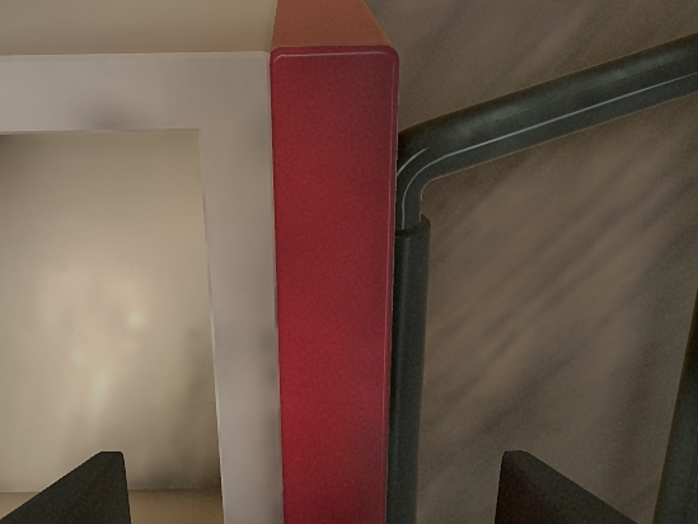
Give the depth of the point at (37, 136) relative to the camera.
The point at (37, 136) lies at roughly 5.8 inches from the camera.
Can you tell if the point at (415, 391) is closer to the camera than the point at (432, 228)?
yes
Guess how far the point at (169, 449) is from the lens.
Along the camera's viewing axis, the point at (169, 449) is 6.9 inches out.
